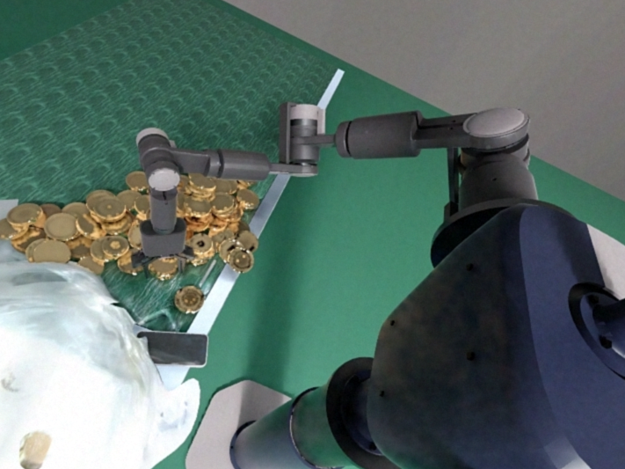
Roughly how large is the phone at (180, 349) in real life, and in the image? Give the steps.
True size ~ 13.1 cm
Endpoints: (147, 347), (207, 351)
Apparent size = sqrt((207 - 147)**2 + (351 - 347)**2) = 60 px
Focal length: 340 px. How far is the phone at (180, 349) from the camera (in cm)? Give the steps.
Distance = focal length * true size / apparent size = 340 * 13.1 / 60 = 74.2 cm
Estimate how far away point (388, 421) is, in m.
0.36
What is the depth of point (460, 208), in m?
0.51
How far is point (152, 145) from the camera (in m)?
0.56
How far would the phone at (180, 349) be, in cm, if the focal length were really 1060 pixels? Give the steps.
Distance = focal length * true size / apparent size = 1060 * 13.1 / 60 = 231.4 cm
